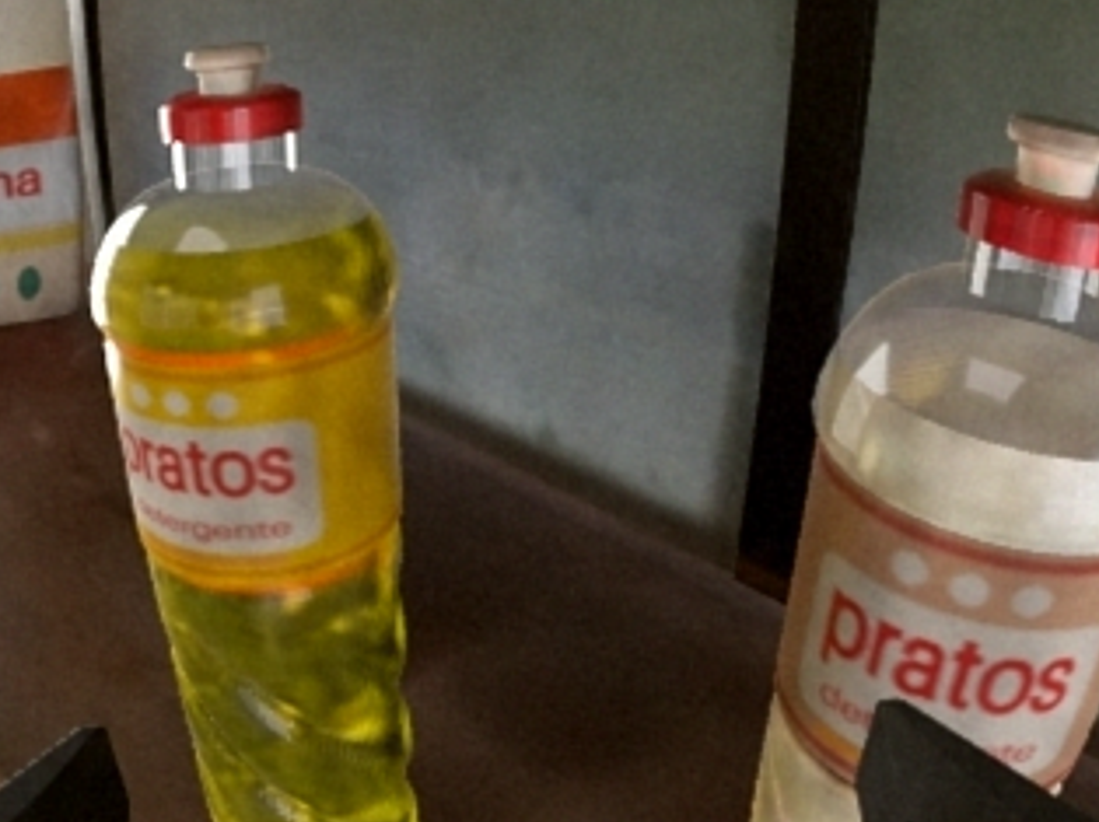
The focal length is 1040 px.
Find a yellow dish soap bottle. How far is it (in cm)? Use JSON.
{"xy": [292, 292], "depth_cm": 18.3}
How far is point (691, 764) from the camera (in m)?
0.35
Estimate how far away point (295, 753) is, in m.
0.24
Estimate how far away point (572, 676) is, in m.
0.40
